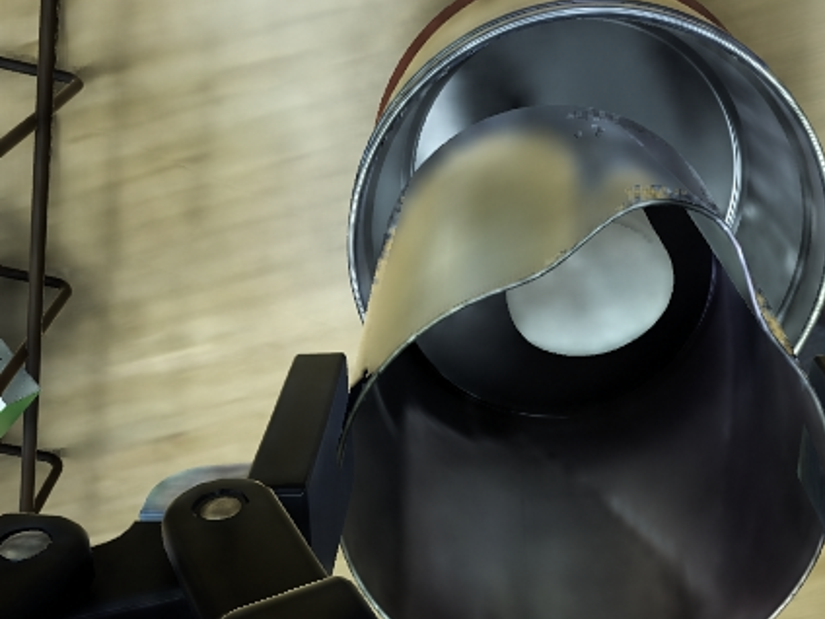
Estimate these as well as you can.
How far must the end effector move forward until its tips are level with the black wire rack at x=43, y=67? The black wire rack at x=43, y=67 is 4.7 in ahead.
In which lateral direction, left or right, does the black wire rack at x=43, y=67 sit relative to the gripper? For the black wire rack at x=43, y=67, it's left.
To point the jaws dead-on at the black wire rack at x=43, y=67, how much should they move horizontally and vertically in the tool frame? Shift 4.9 in to the left and 1.0 in up.
